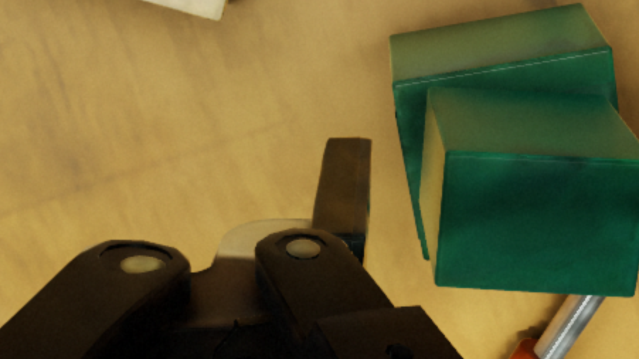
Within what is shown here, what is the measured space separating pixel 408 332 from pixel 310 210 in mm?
130

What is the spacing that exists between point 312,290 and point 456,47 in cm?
9.4

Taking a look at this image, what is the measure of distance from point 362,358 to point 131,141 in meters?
0.139

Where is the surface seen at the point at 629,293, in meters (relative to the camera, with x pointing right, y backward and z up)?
(0.049, -0.165, -0.018)

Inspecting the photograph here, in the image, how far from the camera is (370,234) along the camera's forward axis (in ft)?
0.759

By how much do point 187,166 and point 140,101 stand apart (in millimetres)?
17

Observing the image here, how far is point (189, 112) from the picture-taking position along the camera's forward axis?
8.74 inches

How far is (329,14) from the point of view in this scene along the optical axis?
21.2 cm

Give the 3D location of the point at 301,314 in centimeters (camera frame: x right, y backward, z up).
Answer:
(-0.2, -11.0, -1.4)

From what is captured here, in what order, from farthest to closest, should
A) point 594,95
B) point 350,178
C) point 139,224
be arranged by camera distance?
point 139,224
point 594,95
point 350,178

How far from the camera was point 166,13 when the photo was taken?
213mm

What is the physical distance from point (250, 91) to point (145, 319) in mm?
113

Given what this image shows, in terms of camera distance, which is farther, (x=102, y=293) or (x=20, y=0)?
(x=20, y=0)

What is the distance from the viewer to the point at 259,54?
0.216 m

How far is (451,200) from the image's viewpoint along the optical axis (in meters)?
0.161

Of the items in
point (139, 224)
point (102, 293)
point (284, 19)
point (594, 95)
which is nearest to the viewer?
point (102, 293)

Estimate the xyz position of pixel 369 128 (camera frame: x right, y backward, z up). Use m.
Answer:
(0.010, -0.221, 0.011)

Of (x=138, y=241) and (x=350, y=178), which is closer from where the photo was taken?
(x=138, y=241)

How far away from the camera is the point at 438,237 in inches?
6.46

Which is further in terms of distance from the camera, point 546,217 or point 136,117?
point 136,117

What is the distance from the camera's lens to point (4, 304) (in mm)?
244

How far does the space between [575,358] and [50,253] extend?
122mm

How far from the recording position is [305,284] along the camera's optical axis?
0.116m
